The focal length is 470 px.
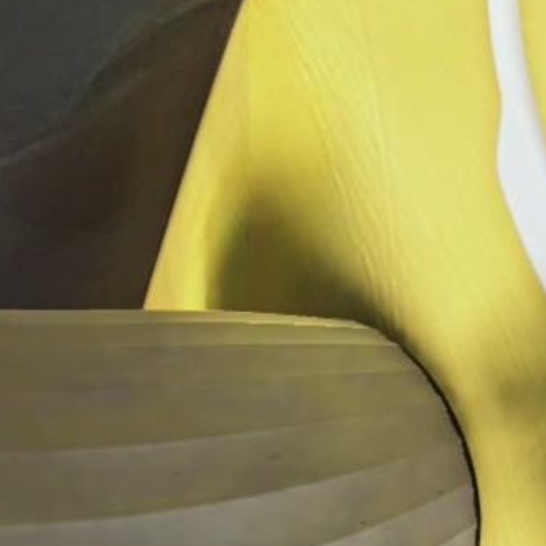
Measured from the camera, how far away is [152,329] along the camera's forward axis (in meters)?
0.155

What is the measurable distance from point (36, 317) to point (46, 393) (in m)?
0.048

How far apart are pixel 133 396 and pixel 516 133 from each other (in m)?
0.140

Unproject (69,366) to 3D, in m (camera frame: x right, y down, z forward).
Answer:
(-0.058, 0.027, 0.124)

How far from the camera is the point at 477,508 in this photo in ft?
0.491

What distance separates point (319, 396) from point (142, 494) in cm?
6.5

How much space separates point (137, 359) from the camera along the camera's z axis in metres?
0.135

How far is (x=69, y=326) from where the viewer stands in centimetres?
14.5

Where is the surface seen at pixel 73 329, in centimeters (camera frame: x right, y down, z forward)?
(-6.6, 1.9, 14.4)

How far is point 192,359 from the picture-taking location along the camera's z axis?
0.466 ft

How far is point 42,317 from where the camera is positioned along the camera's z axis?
15.2cm

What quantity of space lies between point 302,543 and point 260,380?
2.02 inches

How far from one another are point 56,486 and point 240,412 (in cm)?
5.5

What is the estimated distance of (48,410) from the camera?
0.108 meters

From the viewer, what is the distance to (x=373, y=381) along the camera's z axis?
6.33 inches

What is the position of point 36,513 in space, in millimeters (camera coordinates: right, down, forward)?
(-53, 56, 88)

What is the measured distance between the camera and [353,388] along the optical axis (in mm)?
154

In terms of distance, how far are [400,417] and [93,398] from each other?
10.0 centimetres
